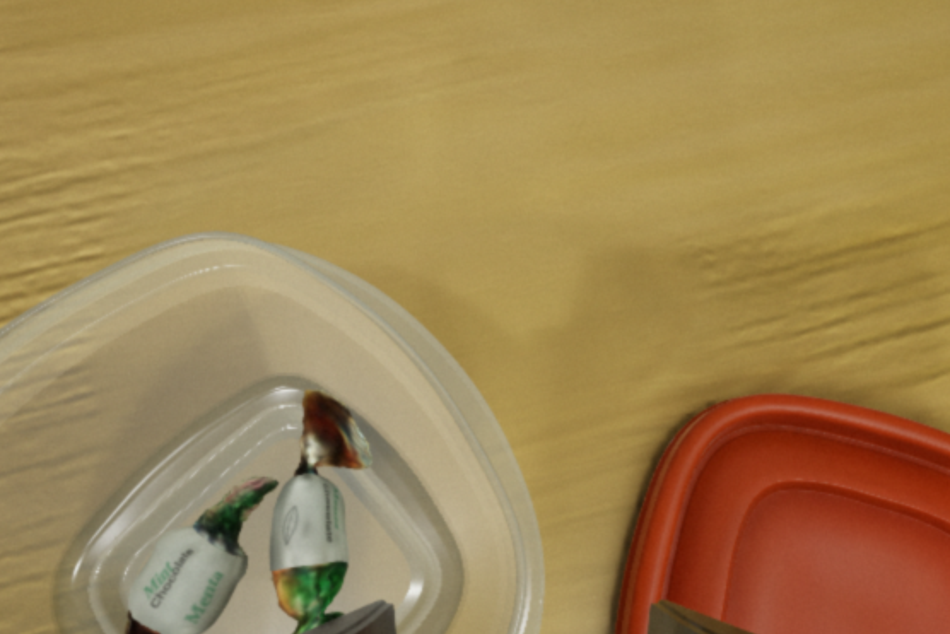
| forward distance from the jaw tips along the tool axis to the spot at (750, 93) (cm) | 16.9 |
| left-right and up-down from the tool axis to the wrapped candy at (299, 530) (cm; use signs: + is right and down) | [-5.1, 2.9] |
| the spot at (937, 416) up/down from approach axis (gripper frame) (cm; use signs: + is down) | 2.6 |
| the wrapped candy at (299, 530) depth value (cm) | 17.5 |
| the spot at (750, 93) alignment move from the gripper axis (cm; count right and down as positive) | [8.1, -4.8] |
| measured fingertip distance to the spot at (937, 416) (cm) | 15.1 |
